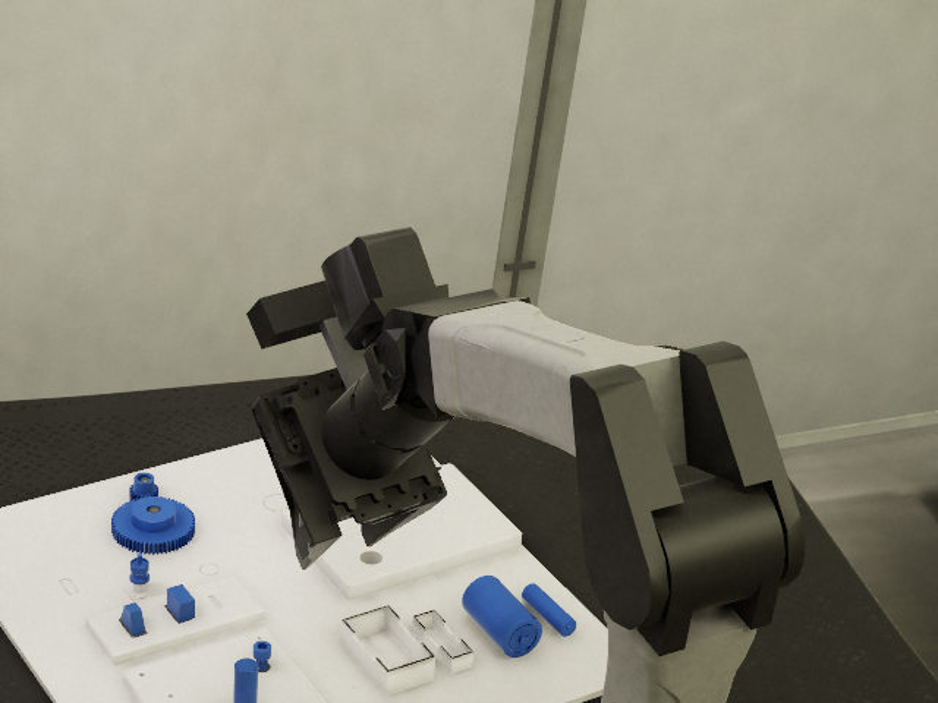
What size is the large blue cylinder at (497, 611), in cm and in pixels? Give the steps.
Actual span ≈ 6.5 cm
Opposite edges: (470, 582), (532, 648)
Span in the image = √((532 − 470)² + (648 − 582)²) = 91 px
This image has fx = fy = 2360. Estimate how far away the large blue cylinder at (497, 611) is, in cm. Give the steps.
Depth = focal length × actual span ÷ span in the image = 2360 × 6.5 ÷ 91 = 168.6 cm
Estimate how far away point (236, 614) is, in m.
1.68
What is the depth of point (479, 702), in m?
1.63
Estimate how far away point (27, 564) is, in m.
1.72
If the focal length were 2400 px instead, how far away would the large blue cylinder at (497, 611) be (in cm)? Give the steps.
Depth = focal length × actual span ÷ span in the image = 2400 × 6.5 ÷ 91 = 171.4 cm
